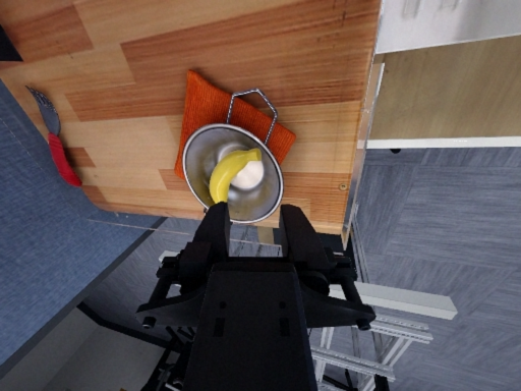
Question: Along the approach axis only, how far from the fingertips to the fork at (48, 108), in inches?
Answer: 5.7

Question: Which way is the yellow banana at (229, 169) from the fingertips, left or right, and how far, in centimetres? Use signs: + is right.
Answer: -2.5

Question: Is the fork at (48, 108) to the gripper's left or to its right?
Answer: left

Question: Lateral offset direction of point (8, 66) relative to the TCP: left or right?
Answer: left

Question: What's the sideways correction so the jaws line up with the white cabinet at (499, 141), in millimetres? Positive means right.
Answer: +290

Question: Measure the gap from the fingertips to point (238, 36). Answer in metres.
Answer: 0.134

